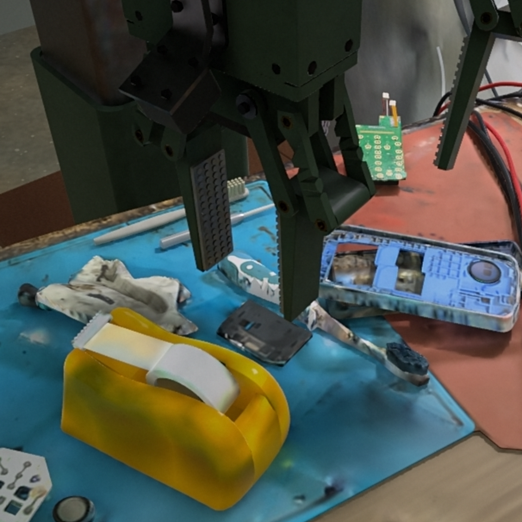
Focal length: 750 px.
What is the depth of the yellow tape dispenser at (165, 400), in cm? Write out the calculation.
Physical span ≈ 10.8 cm
Opposite edges: (71, 352), (275, 456)
Span in pixels = sqrt((275 - 71)^2 + (456 - 352)^2) = 229 px
Depth = focal length * physical span / span in pixels = 750 * 10.8 / 229 = 35.4 cm
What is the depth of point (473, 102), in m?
0.398
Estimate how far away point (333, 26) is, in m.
0.273
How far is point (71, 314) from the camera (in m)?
0.416
